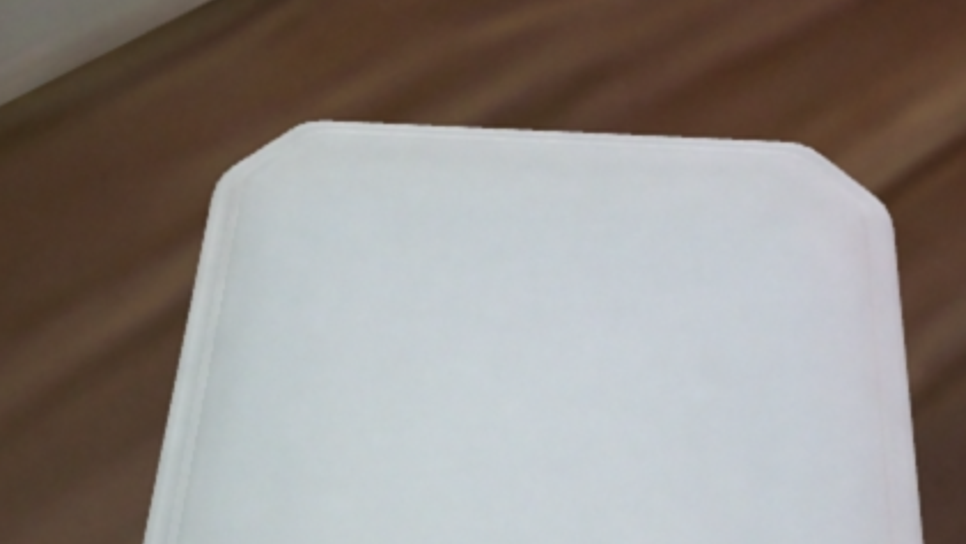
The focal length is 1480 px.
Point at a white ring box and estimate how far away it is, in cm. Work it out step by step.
Position in the image: (622, 395)
Edges: (152, 502), (919, 502)
Size in the image = 919 - 152 = 767 px
Physical size ~ 4.8 cm
Distance from the camera = focal length * physical size / size in the image = 1480 * 4.8 / 767 = 9.3 cm
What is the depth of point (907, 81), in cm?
24.5
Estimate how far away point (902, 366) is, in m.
0.10
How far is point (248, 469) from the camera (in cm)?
9.3
